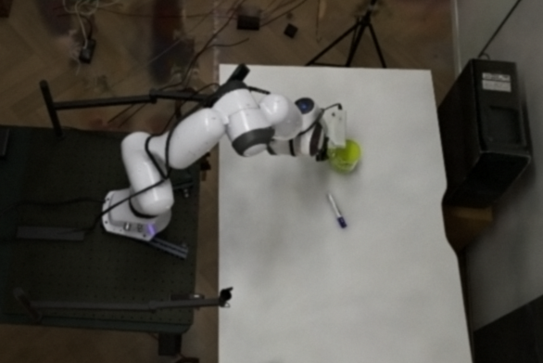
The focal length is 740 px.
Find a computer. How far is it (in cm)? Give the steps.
Location: (474, 132)
Edge pixels: (480, 58), (487, 207)
Size in pixels = √((487 - 480)² + (207 - 58)²) = 149 px
True size ≈ 56.4 cm
Distance = focal length · true size / size in pixels = 740 · 56.4 / 149 = 280.1 cm
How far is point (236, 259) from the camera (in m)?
2.46
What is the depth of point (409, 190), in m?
2.58
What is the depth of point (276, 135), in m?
2.08
